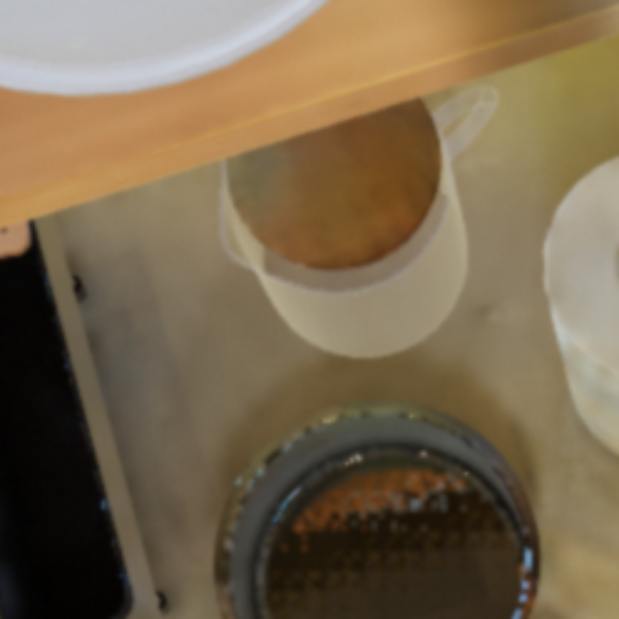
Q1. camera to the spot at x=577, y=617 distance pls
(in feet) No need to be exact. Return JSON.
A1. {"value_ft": 6}

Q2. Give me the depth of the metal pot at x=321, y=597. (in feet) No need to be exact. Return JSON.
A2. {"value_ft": 6}

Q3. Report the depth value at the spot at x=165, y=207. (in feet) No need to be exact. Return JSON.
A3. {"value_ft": 6}

